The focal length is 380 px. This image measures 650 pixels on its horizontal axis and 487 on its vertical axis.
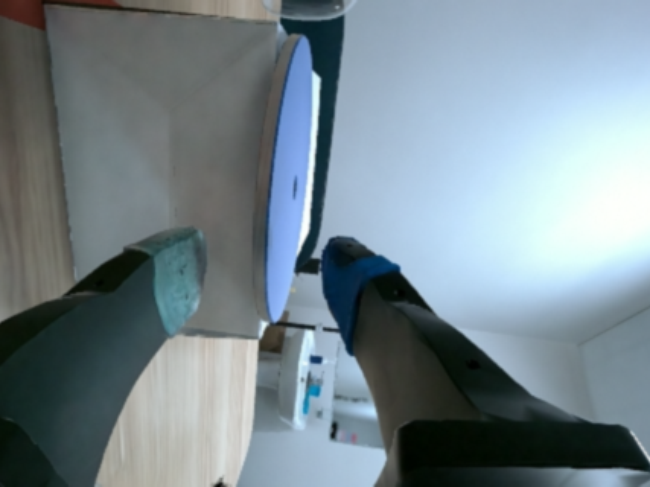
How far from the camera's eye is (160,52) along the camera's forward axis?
0.121m

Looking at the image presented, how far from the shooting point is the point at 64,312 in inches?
2.56

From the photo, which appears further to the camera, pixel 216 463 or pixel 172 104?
pixel 216 463

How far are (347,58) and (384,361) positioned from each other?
1.199 meters

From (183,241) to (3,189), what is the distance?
0.067 meters

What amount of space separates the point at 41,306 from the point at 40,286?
3.34 inches

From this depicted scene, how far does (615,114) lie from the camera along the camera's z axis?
1192mm

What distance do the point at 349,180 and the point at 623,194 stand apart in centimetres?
102.3

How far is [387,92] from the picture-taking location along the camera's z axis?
3.983ft

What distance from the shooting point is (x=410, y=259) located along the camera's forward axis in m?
2.020

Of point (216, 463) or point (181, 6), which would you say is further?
point (216, 463)

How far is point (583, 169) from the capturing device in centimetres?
138.4

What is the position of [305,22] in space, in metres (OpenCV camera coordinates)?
(-0.028, -0.309, 0.529)

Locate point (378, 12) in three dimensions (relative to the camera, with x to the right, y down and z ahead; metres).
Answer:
(0.142, -0.616, 1.020)

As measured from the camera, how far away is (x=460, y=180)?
4.916ft

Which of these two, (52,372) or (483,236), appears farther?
(483,236)

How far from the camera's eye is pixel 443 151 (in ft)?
4.554
